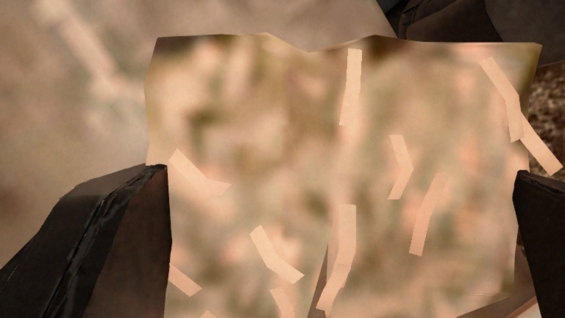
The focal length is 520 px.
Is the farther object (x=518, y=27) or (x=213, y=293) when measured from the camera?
(x=518, y=27)

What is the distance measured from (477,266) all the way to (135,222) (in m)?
0.066

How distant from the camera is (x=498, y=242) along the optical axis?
10.2cm

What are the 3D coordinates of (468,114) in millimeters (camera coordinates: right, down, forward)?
(34, -8, 95)

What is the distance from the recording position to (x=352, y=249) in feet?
0.319

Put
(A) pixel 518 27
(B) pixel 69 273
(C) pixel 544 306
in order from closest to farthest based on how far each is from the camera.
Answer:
(B) pixel 69 273 < (C) pixel 544 306 < (A) pixel 518 27

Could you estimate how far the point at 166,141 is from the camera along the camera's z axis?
0.315 ft

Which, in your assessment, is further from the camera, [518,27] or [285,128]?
[518,27]

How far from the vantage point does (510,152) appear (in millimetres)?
101

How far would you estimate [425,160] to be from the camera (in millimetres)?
96

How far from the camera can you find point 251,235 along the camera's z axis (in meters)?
0.098

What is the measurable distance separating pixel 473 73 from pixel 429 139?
0.015m

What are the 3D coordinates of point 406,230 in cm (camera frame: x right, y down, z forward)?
(2.4, 1.4, 10.0)

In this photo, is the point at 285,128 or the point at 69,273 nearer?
the point at 69,273

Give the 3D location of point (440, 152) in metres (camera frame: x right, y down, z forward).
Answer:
(0.029, -0.001, 0.096)

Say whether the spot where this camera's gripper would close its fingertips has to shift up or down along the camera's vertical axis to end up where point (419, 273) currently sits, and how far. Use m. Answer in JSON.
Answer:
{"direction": "down", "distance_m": 0.019}

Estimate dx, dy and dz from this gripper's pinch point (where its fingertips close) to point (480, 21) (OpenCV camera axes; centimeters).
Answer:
(15.3, -11.7, 33.1)

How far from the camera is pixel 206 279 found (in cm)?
10.1

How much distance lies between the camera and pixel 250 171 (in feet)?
0.318

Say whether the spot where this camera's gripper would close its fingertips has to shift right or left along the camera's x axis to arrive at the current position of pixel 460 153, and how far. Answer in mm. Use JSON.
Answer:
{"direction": "right", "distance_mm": 21}

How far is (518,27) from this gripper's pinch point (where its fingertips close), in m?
0.362

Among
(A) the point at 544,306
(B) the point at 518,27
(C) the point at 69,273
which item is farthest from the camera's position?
(B) the point at 518,27

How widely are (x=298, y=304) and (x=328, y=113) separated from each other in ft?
0.123

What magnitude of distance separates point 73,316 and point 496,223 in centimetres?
7.8

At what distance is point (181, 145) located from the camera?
0.096 metres

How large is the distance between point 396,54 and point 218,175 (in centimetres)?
4.0

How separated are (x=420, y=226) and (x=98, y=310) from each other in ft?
0.195
